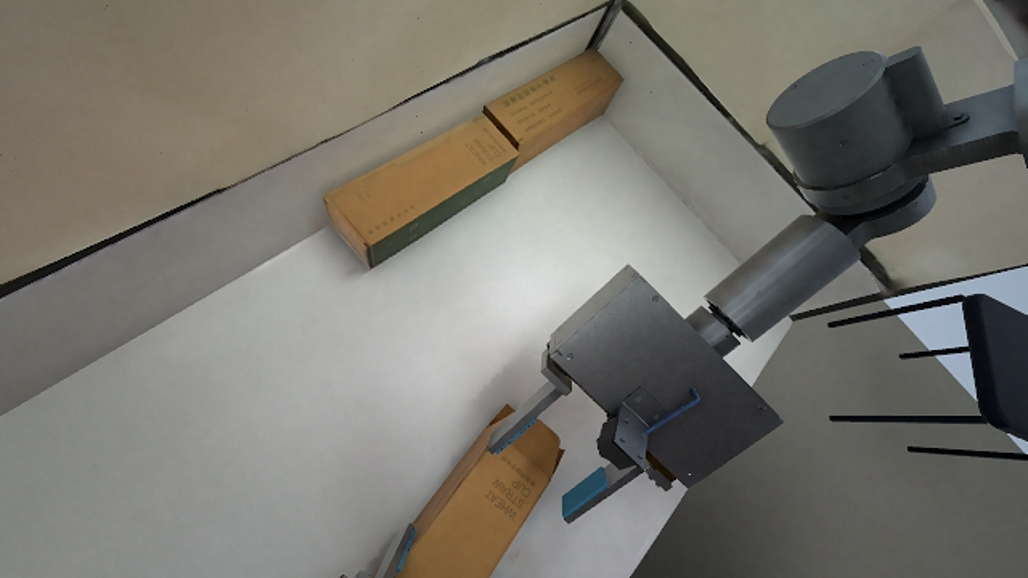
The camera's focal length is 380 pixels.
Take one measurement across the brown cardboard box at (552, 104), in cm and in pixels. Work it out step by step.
Physical size ≈ 9.2 cm
Opposite edges: (535, 78), (571, 134)
Size in pixels = √((571 − 535)² + (134 − 78)²) = 67 px
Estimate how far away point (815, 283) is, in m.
0.239
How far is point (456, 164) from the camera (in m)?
0.423
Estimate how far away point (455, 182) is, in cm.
41.6
